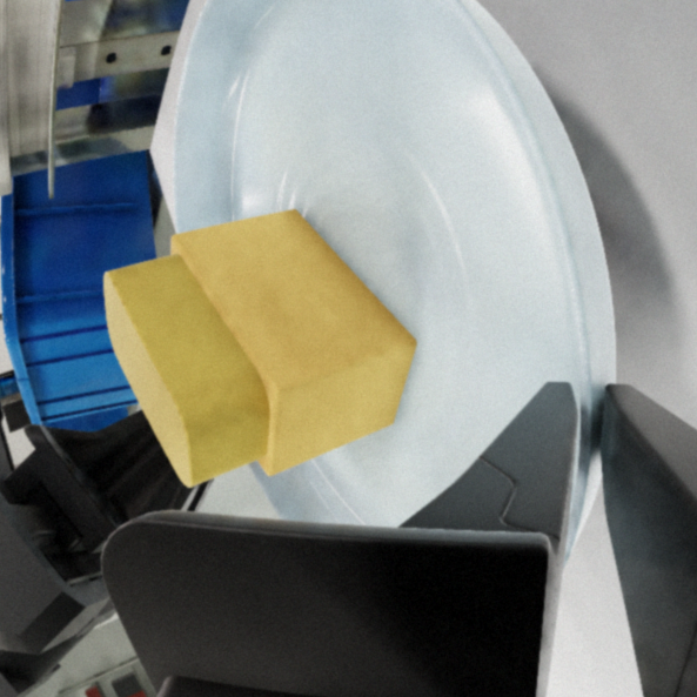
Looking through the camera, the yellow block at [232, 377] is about 144 mm away.
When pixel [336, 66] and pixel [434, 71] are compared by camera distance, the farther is pixel [336, 66].
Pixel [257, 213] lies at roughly 219 mm from the camera.
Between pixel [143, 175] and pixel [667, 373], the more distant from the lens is pixel [143, 175].
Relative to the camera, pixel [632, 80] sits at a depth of 134 mm.
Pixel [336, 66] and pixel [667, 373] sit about 111 mm from each other.
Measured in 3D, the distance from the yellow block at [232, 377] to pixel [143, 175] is 676 mm.
